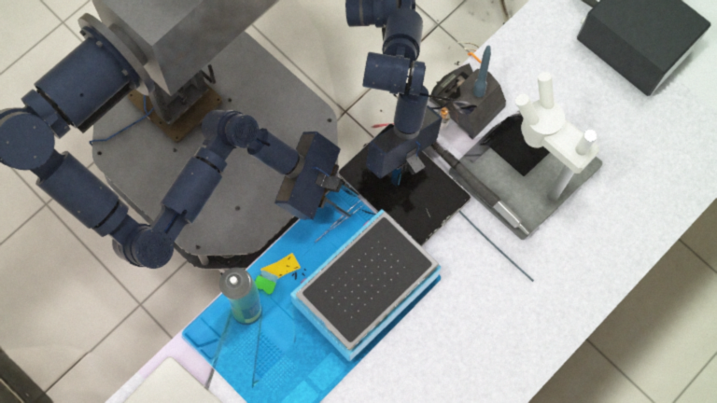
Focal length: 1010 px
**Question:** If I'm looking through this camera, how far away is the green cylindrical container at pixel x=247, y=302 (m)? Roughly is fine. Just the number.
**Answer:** 1.9

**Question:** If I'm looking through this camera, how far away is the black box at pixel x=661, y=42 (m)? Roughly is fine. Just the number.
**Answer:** 2.1

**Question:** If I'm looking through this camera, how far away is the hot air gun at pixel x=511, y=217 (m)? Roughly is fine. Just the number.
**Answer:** 2.1

